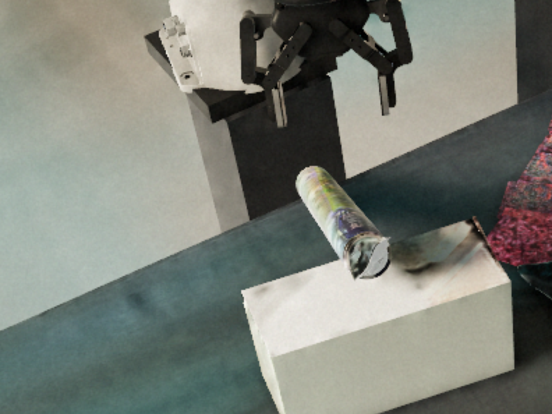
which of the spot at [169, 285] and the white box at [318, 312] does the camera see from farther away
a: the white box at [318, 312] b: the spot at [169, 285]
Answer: b
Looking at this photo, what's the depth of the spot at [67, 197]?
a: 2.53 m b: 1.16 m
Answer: a
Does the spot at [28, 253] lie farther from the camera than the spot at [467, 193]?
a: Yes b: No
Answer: a
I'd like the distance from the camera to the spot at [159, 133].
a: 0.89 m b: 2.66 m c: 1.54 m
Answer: b
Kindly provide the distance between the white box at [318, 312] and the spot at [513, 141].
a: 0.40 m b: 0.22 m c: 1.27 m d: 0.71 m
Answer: a
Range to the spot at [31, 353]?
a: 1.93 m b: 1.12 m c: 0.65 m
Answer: b
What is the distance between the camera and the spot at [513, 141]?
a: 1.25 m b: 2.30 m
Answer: a
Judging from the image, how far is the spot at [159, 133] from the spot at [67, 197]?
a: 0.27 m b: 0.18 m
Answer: a
